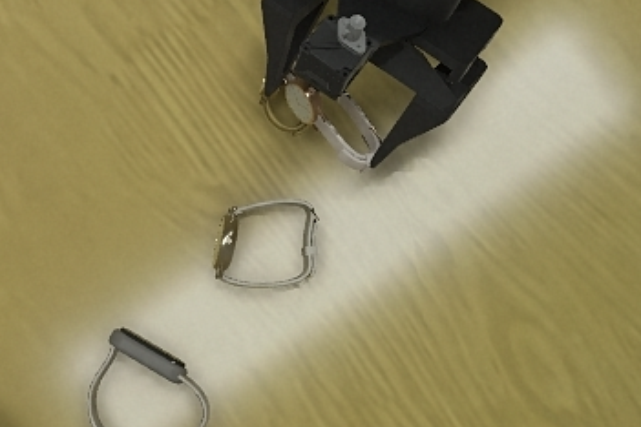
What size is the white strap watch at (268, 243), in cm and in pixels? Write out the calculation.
Actual size ≈ 5.9 cm
Edges: (215, 243), (315, 243)
Size in pixels = 315 - 215 = 100 px
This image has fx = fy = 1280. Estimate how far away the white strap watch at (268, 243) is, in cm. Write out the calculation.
Depth = focal length × actual size / size in pixels = 1280 × 5.9 / 100 = 75.5 cm
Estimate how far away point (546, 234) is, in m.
0.74
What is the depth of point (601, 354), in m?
0.73
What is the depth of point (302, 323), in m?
0.75
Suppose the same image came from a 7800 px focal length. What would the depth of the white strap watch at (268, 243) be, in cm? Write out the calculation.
Depth = focal length × actual size / size in pixels = 7800 × 5.9 / 100 = 460.2 cm
